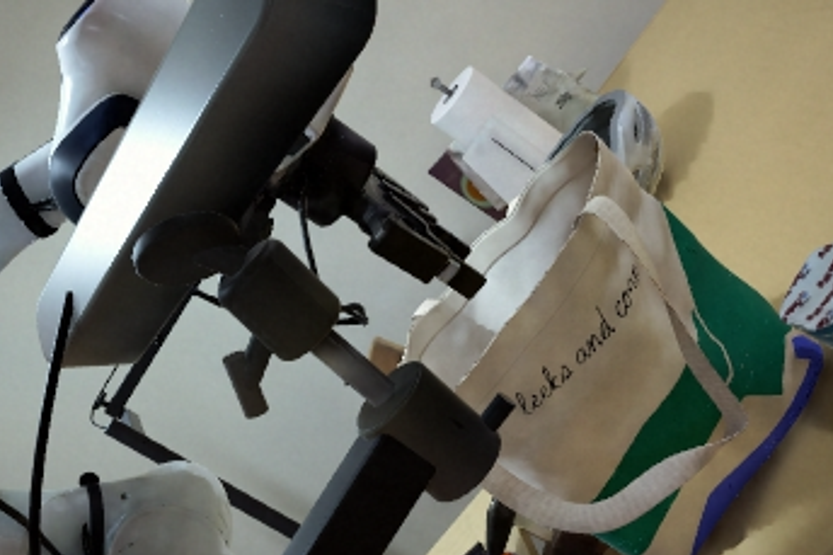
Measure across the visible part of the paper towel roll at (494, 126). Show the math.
Real size ≈ 13.7 cm
Opposite edges: (467, 163), (515, 99)
Size in the image = √((515 - 467)² + (163 - 99)²) = 80 px
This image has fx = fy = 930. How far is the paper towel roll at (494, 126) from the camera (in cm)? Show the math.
Distance = focal length × real size / size in the image = 930 × 13.7 / 80 = 159.3 cm
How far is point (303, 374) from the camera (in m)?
2.170
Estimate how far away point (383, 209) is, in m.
0.686
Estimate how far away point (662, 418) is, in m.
0.834
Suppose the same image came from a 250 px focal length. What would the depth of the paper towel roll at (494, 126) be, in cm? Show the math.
Distance = focal length × real size / size in the image = 250 × 13.7 / 80 = 42.8 cm
